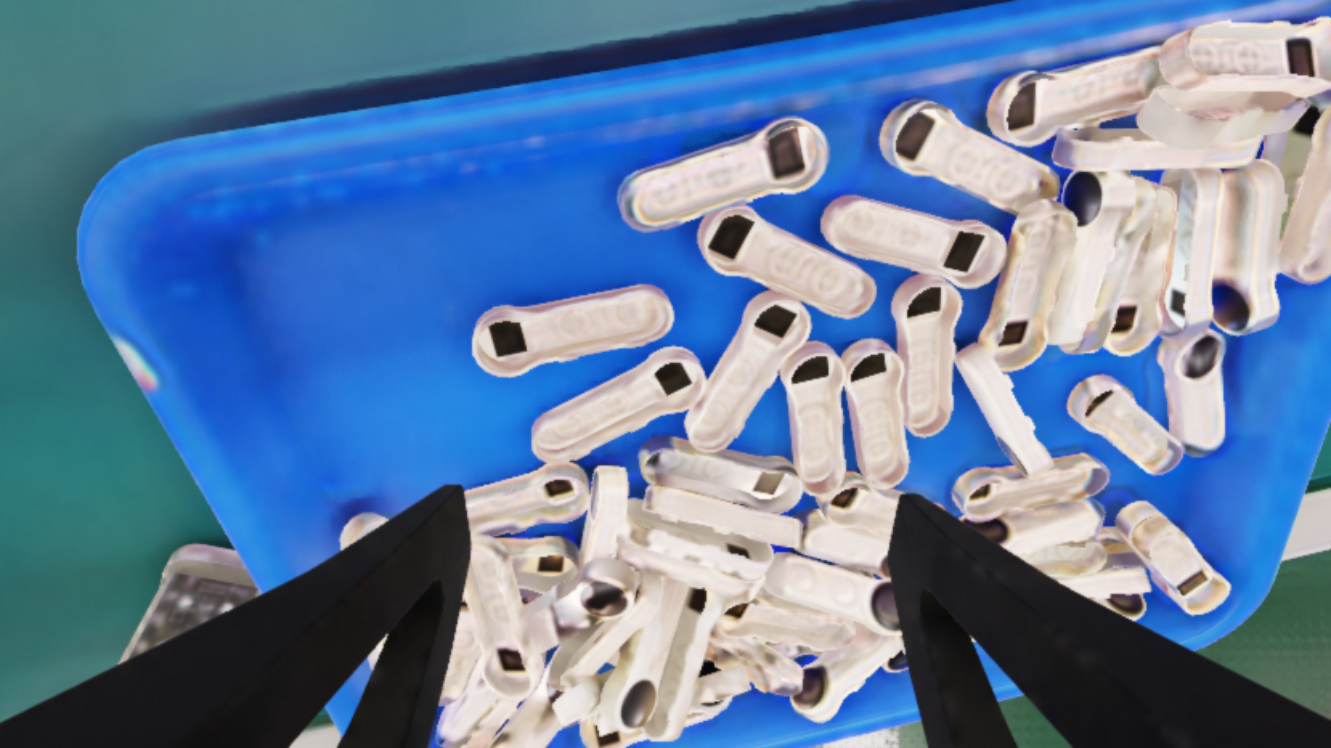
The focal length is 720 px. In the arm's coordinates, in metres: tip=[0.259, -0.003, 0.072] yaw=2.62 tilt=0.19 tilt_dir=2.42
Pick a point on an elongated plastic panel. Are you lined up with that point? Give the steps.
Elongated plastic panel: pixel (623, 318)
Where the gripper would land: (613, 273)
Gap right in the image ≈ 0.002 m
Gap up in the image ≈ -0.014 m
Image right, in the arm's axes = (cos(yaw), sin(yaw)) = (cos(2.62), sin(2.62)) = (-0.867, 0.498)
Image up, in the arm's axes = (-sin(yaw), cos(yaw)) = (-0.498, -0.867)
Move = gap right × image right + gap up × image up = 0.002 × (-0.867, 0.498) + (-0.014) × (-0.498, -0.867) = (0.005, 0.013) m
New position = tip + move = (0.259, -0.003) + (0.005, 0.013) = (0.264, 0.010) m
Length of the move = √(0.005² + 0.013²) = 0.014 m
Lined up (within 0.02 m)? 0.014 < 0.02, so yes
